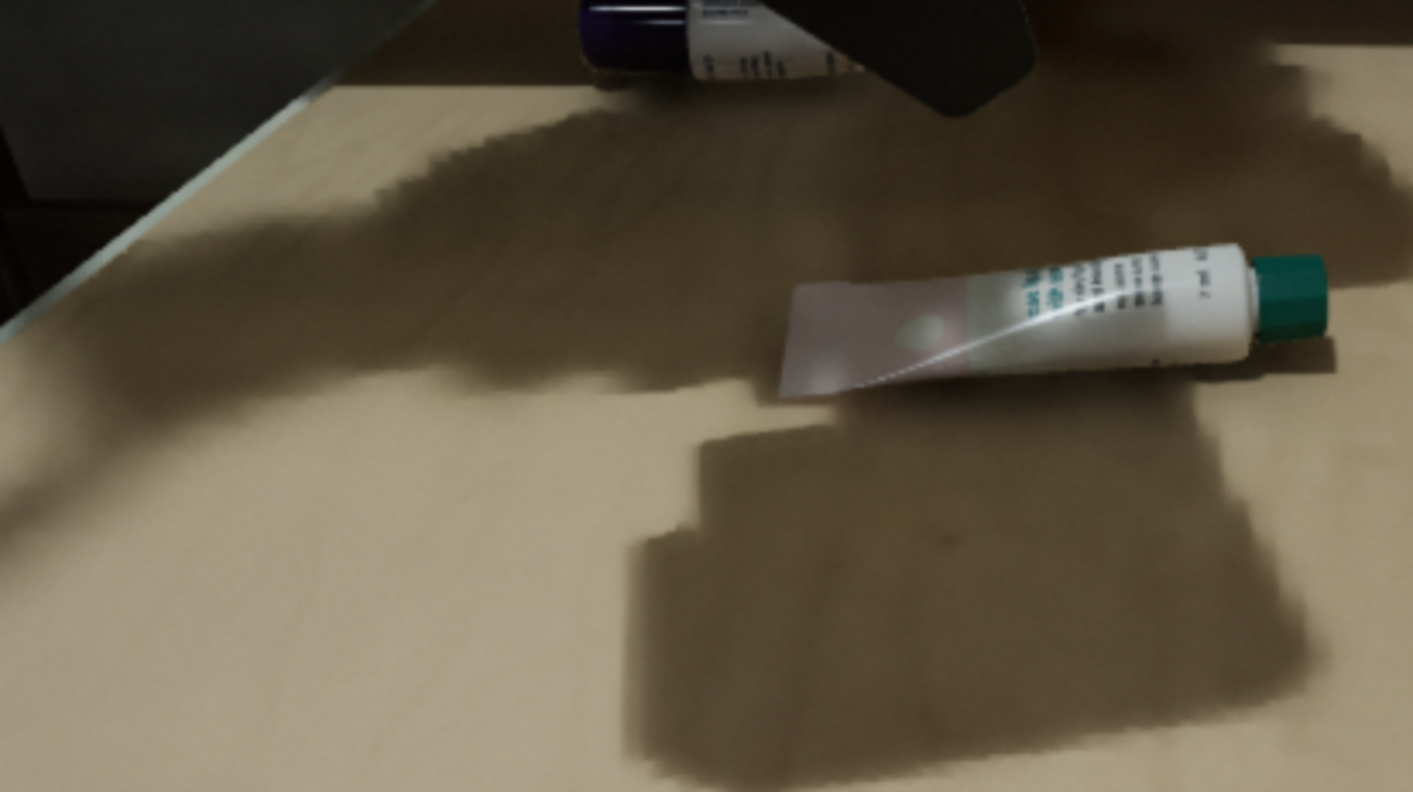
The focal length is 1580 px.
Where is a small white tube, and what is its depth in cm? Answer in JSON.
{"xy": [1082, 310], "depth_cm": 19.8}
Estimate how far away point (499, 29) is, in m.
0.33
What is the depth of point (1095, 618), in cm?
16.6
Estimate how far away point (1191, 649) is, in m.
0.16
